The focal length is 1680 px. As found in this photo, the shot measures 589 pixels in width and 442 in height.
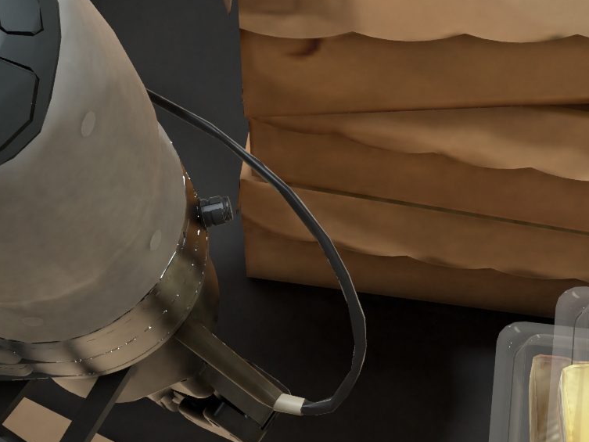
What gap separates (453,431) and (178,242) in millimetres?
326

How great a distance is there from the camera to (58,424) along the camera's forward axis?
809 mm

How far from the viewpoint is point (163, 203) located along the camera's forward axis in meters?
0.51

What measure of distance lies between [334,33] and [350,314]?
0.425ft

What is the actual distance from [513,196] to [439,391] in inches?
4.74

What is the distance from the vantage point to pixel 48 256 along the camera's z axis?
45.0 cm

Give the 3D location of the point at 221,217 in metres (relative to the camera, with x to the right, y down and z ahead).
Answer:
(-0.024, -0.001, 0.555)

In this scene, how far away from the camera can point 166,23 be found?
95.6 centimetres

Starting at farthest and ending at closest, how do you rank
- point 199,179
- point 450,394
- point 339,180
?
point 199,179, point 450,394, point 339,180

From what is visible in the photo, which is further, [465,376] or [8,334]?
[465,376]

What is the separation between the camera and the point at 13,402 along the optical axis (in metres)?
0.57

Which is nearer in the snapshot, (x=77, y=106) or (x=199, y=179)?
(x=77, y=106)

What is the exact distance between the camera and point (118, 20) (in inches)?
37.72

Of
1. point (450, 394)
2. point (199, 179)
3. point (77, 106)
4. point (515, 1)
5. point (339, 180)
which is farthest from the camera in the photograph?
point (199, 179)

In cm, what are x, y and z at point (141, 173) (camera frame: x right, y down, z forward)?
(-4.2, -1.3, 46.5)

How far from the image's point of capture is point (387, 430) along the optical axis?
2.663ft

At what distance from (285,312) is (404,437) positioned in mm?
91

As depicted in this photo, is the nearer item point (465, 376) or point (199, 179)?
point (465, 376)

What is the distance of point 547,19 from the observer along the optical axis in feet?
2.07

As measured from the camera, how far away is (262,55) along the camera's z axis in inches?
25.65

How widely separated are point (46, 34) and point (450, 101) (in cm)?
29.4

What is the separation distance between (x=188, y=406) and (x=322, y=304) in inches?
7.00

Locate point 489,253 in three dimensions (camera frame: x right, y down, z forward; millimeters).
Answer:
(92, 15, 797)
